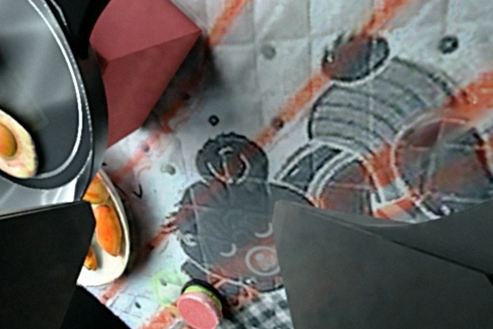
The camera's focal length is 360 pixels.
Question: how far ahead along the gripper direction is pixel 483,81
In centimeters, please.
Answer: 9cm

Question: how far ahead along the gripper direction is the pink round disc at 192,307
In centimeters, please.
Answer: 8cm

Question: Gripper needs to go left or right to reach pixel 483,81?
Answer: Right

